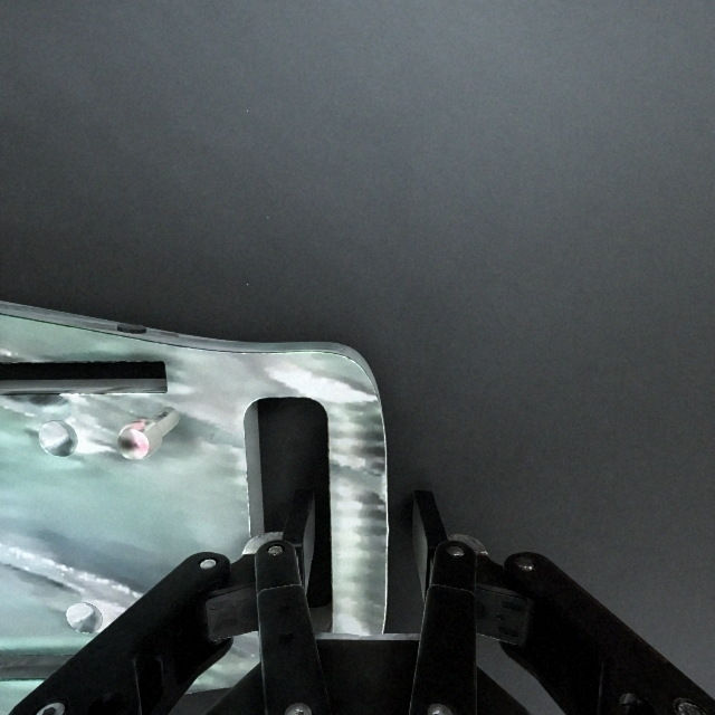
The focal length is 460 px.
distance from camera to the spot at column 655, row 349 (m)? approximately 0.171 meters
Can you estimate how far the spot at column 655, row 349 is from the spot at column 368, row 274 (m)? approximately 0.110 meters
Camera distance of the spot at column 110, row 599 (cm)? approximately 16.9 centimeters
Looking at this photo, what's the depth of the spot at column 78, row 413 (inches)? approximately 6.1 inches
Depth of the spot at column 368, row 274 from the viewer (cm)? approximately 16.7 centimeters
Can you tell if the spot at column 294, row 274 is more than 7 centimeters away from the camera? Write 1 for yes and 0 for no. 1
